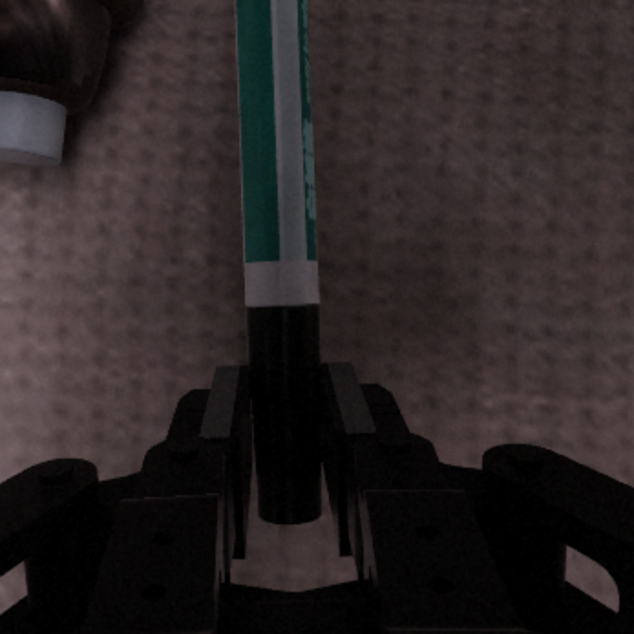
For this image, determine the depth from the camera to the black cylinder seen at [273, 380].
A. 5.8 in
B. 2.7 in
A.
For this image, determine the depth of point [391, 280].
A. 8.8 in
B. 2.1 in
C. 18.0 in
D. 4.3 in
A.
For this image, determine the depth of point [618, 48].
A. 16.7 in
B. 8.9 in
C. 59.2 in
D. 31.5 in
B.
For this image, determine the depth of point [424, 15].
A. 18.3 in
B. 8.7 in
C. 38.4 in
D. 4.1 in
B.
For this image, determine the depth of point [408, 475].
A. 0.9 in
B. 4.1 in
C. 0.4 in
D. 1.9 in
B.
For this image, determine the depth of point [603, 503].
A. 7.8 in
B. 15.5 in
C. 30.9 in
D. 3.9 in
D.
